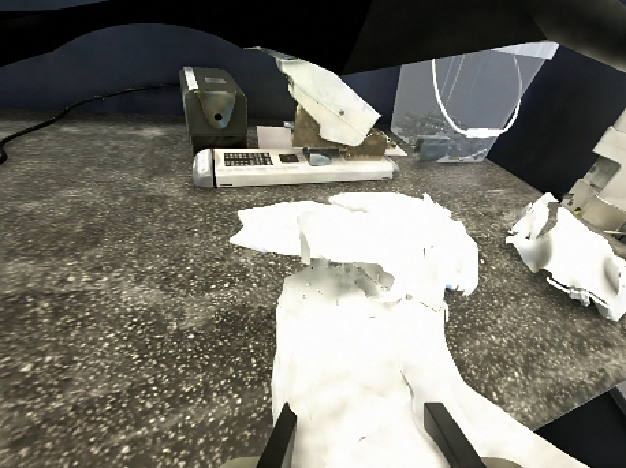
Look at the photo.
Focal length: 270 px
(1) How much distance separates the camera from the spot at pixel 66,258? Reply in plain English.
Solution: Seen from the camera, the spot at pixel 66,258 lies at a depth of 27.3 centimetres.
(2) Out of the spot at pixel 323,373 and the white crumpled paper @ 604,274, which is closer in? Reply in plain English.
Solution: Of the spot at pixel 323,373 and the white crumpled paper @ 604,274, the one in front from the camera's view is the spot at pixel 323,373.
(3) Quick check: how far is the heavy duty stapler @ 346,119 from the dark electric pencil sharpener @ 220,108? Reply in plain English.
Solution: The straight-line distance between the heavy duty stapler @ 346,119 and the dark electric pencil sharpener @ 220,108 is 17.6 centimetres.
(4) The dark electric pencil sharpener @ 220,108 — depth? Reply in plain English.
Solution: From the lens, the dark electric pencil sharpener @ 220,108 is about 39.8 centimetres away.
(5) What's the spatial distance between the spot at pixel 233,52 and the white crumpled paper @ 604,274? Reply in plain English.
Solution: A straight line from the spot at pixel 233,52 to the white crumpled paper @ 604,274 would be 64.2 centimetres long.
